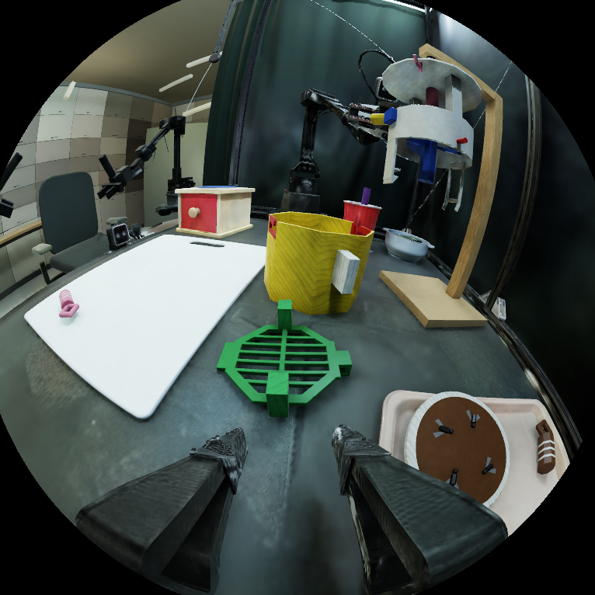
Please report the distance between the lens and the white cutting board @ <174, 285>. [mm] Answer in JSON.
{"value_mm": 244}

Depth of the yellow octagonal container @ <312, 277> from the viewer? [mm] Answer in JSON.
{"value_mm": 217}

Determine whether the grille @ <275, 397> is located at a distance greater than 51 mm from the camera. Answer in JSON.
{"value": true}

